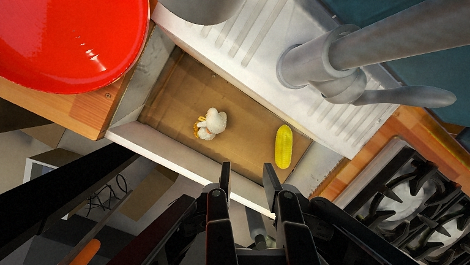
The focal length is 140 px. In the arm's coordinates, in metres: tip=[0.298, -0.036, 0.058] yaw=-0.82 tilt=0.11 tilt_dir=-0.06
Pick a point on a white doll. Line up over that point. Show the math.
White doll: pixel (211, 125)
Going straight down, the gripper lands at: (234, 129)
Gap right in the picture ~ -0.042 m
Gap up in the picture ~ 0.020 m
Picture right, in the arm's axes = (cos(yaw), sin(yaw)) = (cos(-0.82), sin(-0.82)) = (0.682, -0.731)
Picture up, in the arm's axes = (-sin(yaw), cos(yaw)) = (0.731, 0.682)
Move = gap right * picture right + gap up * picture up = -0.042 * (0.682, -0.731) + 0.020 * (0.731, 0.682) = (-0.014, 0.044) m
Target = tip + move = (0.298, -0.036) + (-0.014, 0.044) = (0.284, 0.008) m
Distance to move = sqrt((-0.014)**2 + 0.044**2) = 0.046 m
Lined up before the move (within 0.02 m)? 0.046 >= 0.02, so no
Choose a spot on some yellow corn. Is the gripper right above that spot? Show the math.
Yellow corn: pixel (281, 149)
Going straight down, the gripper lands at: (234, 129)
Gap right in the picture ~ 0.090 m
Gap up in the picture ~ -0.033 m
Picture right, in the arm's axes = (cos(yaw), sin(yaw)) = (cos(-0.82), sin(-0.82)) = (0.682, -0.731)
Picture up, in the arm's axes = (-sin(yaw), cos(yaw)) = (0.731, 0.682)
Move = gap right * picture right + gap up * picture up = 0.090 * (0.682, -0.731) + (-0.033) * (0.731, 0.682) = (0.037, -0.088) m
Target = tip + move = (0.298, -0.036) + (0.037, -0.088) = (0.335, -0.124) m
Distance to move = sqrt(0.037**2 + (-0.088)**2) = 0.095 m
Lined up (within 0.02 m)? 0.095 >= 0.02, so no
